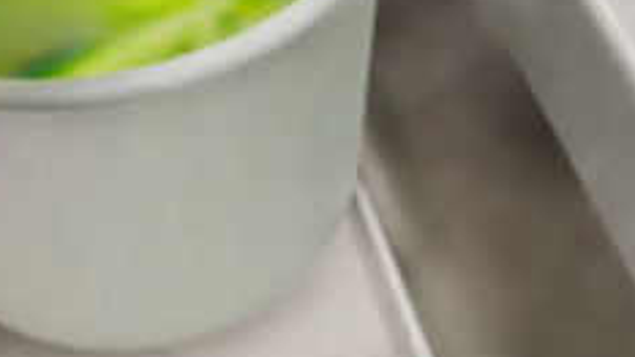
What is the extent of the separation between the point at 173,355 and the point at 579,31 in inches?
4.32

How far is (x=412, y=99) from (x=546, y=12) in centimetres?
38.3

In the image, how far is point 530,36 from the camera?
0.965 ft

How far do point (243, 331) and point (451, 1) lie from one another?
1.396ft

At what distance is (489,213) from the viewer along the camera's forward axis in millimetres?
621

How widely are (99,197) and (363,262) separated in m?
0.084

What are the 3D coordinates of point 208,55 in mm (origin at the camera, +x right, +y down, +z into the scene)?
(-17, -20, 229)

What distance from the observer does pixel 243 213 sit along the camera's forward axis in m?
0.271

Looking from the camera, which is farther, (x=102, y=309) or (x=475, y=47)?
(x=475, y=47)

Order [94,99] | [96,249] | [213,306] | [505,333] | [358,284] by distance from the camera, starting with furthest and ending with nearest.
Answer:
1. [505,333]
2. [358,284]
3. [213,306]
4. [96,249]
5. [94,99]

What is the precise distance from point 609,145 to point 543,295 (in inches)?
13.14

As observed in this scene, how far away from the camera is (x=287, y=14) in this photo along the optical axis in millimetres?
234

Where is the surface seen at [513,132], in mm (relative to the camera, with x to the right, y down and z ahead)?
(89, -21, 653)

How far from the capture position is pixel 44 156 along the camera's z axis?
0.797 ft

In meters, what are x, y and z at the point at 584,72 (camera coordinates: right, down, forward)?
(0.050, -0.020, 0.270)

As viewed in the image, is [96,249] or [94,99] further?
[96,249]

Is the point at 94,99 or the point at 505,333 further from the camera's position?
the point at 505,333

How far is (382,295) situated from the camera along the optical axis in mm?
306

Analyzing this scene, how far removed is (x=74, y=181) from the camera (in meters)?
0.249

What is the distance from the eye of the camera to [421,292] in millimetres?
593

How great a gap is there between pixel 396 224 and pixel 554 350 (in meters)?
0.088

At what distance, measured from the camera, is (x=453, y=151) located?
0.645 m

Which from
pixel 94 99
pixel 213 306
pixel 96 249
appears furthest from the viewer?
pixel 213 306
